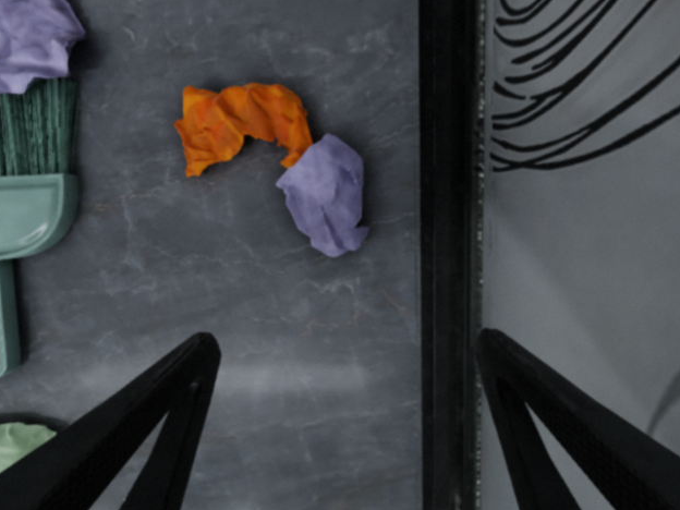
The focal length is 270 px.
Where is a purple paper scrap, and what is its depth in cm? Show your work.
Position in the image: (328, 221)
Endpoints: (302, 156), (363, 239)
Apparent size = √((363 - 302)² + (239 - 156)²) = 103 px
Physical size ≈ 6.2 cm
Distance from the camera = focal length × physical size / apparent size = 270 × 6.2 / 103 = 16.3 cm
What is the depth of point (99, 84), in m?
0.176
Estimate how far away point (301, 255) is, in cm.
17.8
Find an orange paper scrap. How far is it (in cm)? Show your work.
Position in the image: (227, 110)
Endpoints: (178, 132), (305, 121)
Apparent size = √((305 - 178)² + (132 - 121)²) = 127 px
Physical size ≈ 7.9 cm
Distance from the camera = focal length × physical size / apparent size = 270 × 7.9 / 127 = 16.8 cm
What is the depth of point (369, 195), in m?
0.175
